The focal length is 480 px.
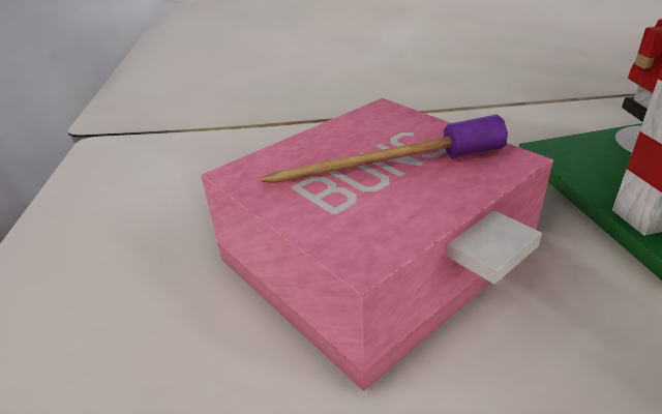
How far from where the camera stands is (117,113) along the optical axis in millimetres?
362

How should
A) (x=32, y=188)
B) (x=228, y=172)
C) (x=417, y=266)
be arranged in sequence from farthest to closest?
(x=32, y=188) → (x=228, y=172) → (x=417, y=266)

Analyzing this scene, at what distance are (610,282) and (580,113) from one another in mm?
167

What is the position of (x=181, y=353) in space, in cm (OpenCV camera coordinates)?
(-5.5, 5.4, 17.7)

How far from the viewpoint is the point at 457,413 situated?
153 millimetres

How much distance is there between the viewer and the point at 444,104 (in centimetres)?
34.5

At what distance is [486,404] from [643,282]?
0.304 ft

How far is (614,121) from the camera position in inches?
12.24

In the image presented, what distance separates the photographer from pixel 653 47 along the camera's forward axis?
0.791ft

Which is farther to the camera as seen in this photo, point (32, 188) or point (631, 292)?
point (32, 188)

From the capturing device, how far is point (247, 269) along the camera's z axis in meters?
0.20

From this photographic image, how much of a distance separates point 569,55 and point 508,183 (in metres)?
0.30

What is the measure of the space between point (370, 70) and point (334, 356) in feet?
0.97

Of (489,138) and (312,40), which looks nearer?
(489,138)

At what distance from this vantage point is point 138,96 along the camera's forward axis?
388 mm

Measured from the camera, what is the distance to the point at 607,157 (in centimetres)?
25.8

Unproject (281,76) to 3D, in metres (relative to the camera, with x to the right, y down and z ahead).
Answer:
(-0.042, -0.111, 0.409)

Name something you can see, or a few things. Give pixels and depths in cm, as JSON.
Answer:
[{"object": "purple tipped stick", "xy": [468, 136], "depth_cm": 18.3}]
